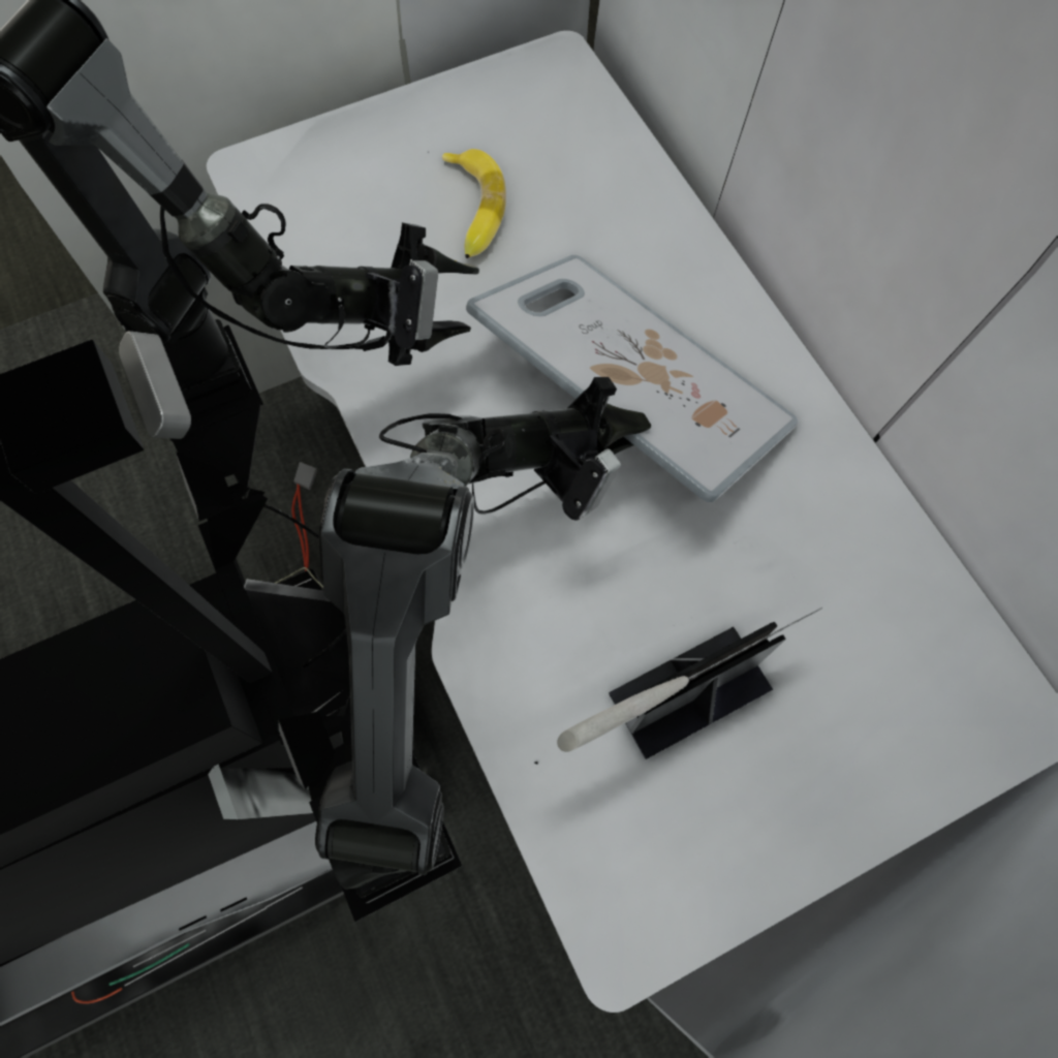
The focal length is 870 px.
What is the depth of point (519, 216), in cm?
118.7
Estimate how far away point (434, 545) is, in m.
0.584
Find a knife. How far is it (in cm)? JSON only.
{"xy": [570, 738], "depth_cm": 78.3}
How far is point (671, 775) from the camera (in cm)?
91.1
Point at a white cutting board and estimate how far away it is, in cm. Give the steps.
Position in the image: (621, 340)
Opposite edges: (521, 277), (756, 463)
Apparent size = √((756 − 521)² + (463 − 277)²) = 300 px
Physical size ≈ 36.6 cm
Depth = focal length × physical size / apparent size = 870 × 36.6 / 300 = 106.1 cm
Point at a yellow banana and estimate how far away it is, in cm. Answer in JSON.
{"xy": [495, 193], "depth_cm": 115.6}
